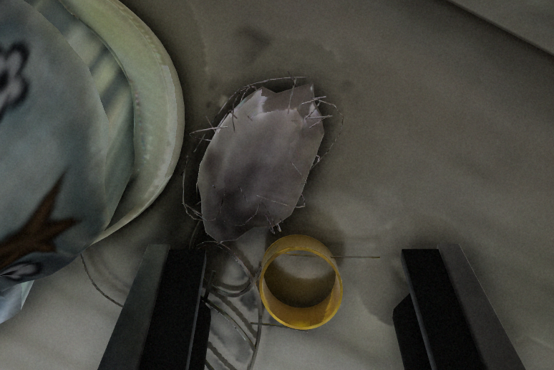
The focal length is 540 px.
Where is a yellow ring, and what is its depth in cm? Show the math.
Position in the image: (293, 320)
Edge pixels: (300, 234), (300, 329)
Size in the image = 329 - 234 = 95 px
Physical size ≈ 2.0 cm
Depth = focal length * physical size / size in the image = 540 * 2.0 / 95 = 11.4 cm
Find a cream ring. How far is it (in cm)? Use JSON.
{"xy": [114, 18], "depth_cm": 11.1}
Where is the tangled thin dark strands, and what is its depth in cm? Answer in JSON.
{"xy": [207, 290], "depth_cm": 12.3}
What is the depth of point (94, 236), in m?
0.10
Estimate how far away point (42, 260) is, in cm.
10.2
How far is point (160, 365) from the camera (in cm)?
8.7
